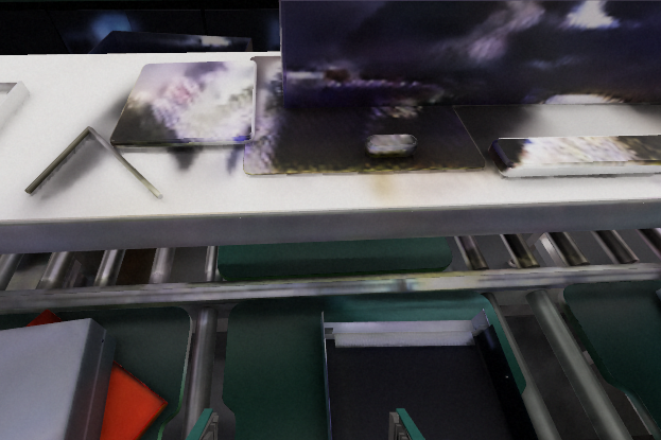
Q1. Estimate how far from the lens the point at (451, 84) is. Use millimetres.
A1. 312 millimeters

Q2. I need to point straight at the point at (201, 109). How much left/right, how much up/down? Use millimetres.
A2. left 98 millimeters / up 209 millimeters

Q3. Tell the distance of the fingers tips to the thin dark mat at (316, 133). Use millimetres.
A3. 255 millimeters

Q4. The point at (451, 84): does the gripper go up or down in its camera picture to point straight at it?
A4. up

